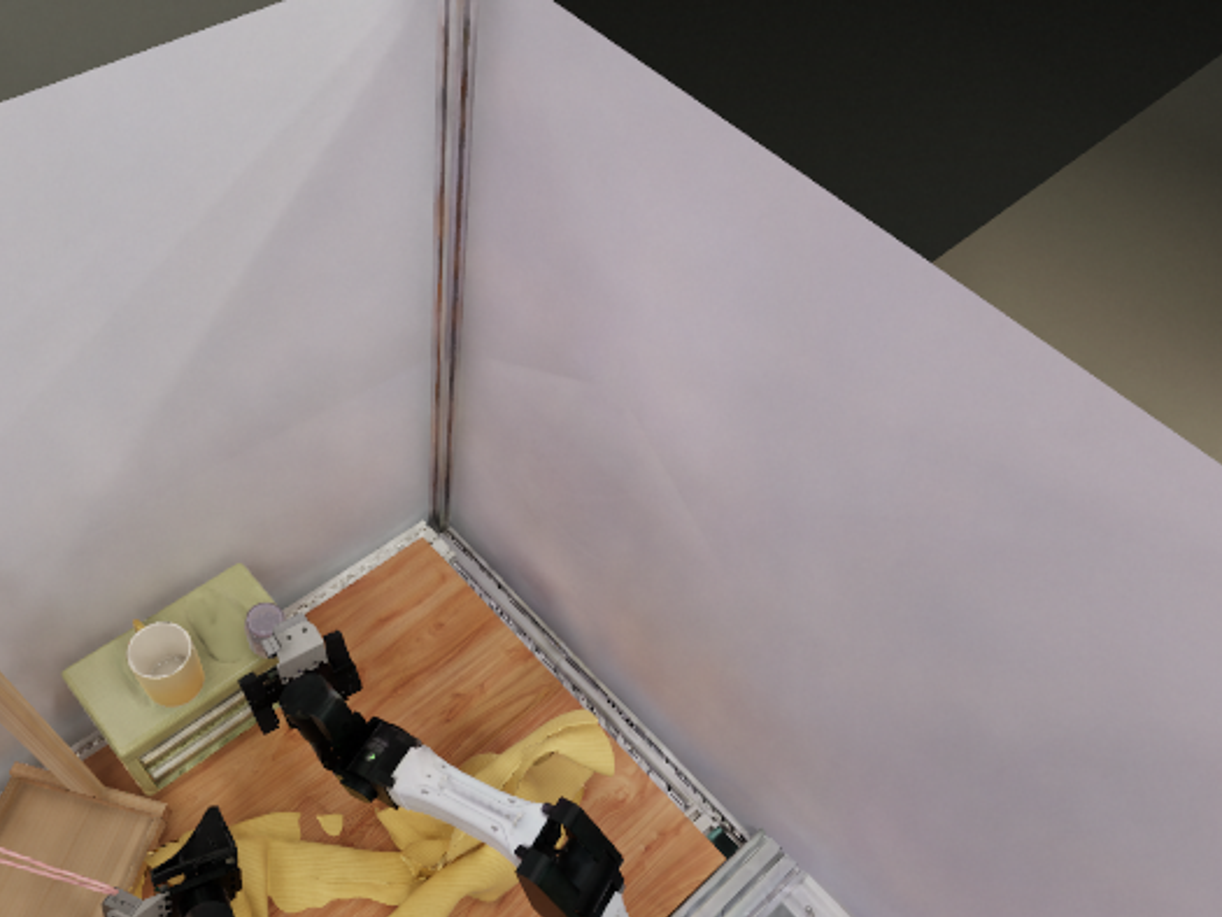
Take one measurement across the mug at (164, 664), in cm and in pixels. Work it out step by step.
Actual size ≈ 11.5 cm
Edges: (151, 624), (179, 706)
Apparent size = √((179 − 151)² + (706 − 624)²) = 87 px
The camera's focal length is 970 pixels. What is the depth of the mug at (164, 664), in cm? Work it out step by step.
Distance = focal length × actual size ÷ apparent size = 970 × 11.5 ÷ 87 = 128.2 cm
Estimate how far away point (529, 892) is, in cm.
98.4
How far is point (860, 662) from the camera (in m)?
1.049
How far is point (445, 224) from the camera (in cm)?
115.3
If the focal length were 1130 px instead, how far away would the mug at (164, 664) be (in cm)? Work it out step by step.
Distance = focal length × actual size ÷ apparent size = 1130 × 11.5 ÷ 87 = 149.4 cm
